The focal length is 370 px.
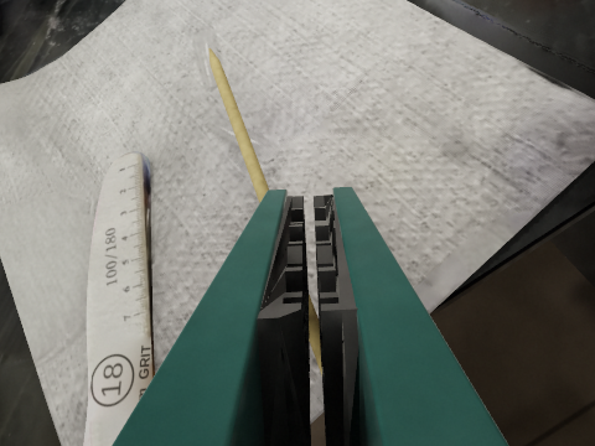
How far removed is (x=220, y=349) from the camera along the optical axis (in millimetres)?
31

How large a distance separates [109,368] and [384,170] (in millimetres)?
114

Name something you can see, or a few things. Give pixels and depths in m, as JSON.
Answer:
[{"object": "white nail file", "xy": [117, 384], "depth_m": 0.125}, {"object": "thin wooden stick", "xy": [215, 62], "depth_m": 0.121}]

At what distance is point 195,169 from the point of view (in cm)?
15.0

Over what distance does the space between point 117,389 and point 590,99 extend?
182mm

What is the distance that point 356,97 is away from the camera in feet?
0.46

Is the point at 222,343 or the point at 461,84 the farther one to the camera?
the point at 461,84

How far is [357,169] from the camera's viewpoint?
130 mm

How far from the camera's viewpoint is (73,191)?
0.16 metres

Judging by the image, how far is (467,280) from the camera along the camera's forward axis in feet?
0.36

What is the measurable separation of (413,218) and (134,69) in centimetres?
14.8

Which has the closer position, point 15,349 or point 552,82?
point 552,82

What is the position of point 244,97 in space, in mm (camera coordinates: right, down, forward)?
(-21, -52, 156)

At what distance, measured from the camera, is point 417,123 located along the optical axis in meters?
0.13

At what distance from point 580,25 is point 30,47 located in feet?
0.86

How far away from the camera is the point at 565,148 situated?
0.11 m

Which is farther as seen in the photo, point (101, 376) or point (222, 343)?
point (101, 376)

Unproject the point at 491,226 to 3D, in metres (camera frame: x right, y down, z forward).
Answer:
(0.060, 0.001, 0.110)
